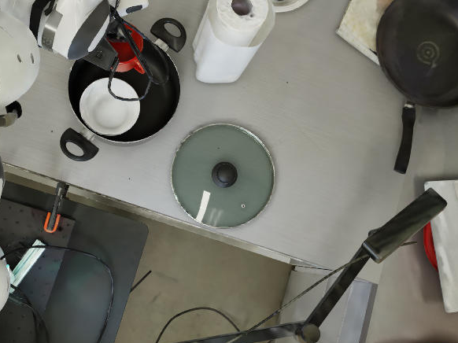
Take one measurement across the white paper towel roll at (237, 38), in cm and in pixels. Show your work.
Physical size ≈ 13.4 cm
Edges: (203, 15), (256, 51)
Size in the image = √((256 - 203)² + (51 - 15)²) = 64 px
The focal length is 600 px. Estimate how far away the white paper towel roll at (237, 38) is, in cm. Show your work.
Depth = focal length · physical size / size in the image = 600 · 13.4 / 64 = 125.6 cm
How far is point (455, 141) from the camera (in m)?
1.53
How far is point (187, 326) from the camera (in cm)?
223.4
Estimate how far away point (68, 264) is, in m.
1.29
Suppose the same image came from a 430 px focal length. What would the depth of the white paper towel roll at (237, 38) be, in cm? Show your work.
Depth = focal length · physical size / size in the image = 430 · 13.4 / 64 = 90.0 cm
